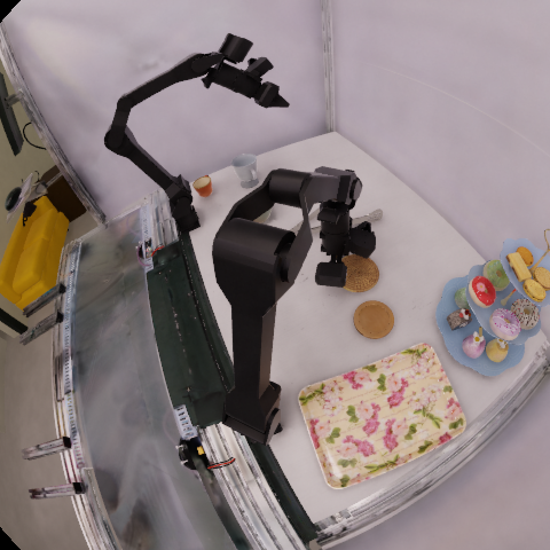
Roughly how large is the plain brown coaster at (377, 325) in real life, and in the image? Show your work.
True size ≈ 9.0 cm
Opposite edges: (359, 305), (388, 334)
Size in pixels = √((388 - 359)² + (334 - 305)²) = 41 px
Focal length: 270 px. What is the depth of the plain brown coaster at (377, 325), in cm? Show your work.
Distance = focal length × true size / size in pixels = 270 × 9.0 / 41 = 59.3 cm
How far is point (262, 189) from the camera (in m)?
0.270
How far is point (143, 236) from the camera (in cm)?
79.5
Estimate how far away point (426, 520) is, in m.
0.284
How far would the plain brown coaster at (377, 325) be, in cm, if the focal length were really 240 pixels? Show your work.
Distance = focal length × true size / size in pixels = 240 × 9.0 / 41 = 52.7 cm
